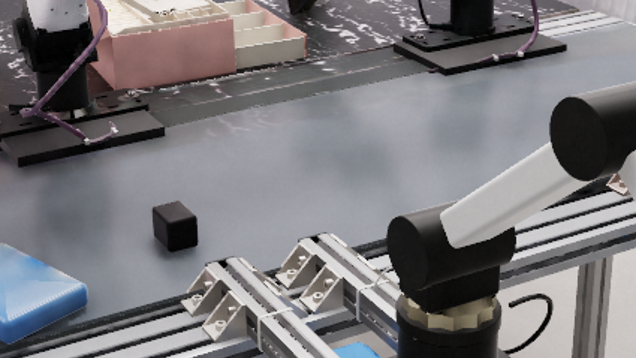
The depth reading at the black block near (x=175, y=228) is 1.12 metres.
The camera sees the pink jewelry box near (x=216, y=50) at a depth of 1.58 metres.
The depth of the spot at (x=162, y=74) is 1.55 metres.
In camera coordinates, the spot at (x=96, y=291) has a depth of 1.06 metres.
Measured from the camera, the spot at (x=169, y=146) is 1.37 metres away.
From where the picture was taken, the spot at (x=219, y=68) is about 1.59 metres away.
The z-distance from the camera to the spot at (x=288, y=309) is 0.99 metres.
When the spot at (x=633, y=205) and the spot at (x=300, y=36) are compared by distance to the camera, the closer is the spot at (x=633, y=205).
